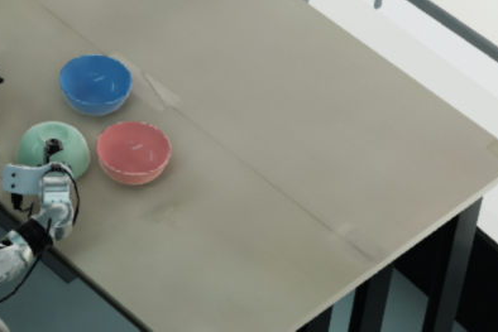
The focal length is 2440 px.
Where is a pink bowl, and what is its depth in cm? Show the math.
Location: (119, 158)
Edge pixels: (96, 152), (170, 152)
Size in pixels = 170 - 96 = 74 px
True size ≈ 13.2 cm
Distance = focal length · true size / size in pixels = 2440 · 13.2 / 74 = 435.2 cm
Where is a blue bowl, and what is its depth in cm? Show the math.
Location: (100, 73)
Edge pixels: (60, 84), (131, 84)
Size in pixels = 131 - 60 = 71 px
True size ≈ 12.9 cm
Distance = focal length · true size / size in pixels = 2440 · 12.9 / 71 = 443.3 cm
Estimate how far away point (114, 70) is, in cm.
450.6
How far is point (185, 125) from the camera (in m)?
4.463
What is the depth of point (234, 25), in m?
4.668
